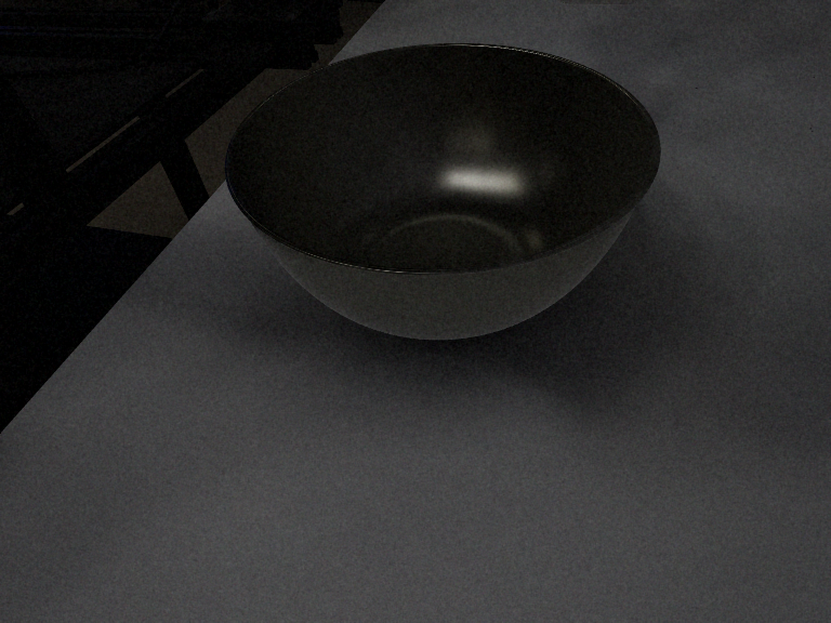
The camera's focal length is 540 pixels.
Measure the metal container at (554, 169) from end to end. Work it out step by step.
Real size ≈ 20.9 cm
Edges: (229, 191), (648, 191)
Size in the image = 648 - 229 = 419 px
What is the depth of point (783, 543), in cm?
21.8
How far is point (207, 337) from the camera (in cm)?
31.3
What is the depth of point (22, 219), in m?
0.44
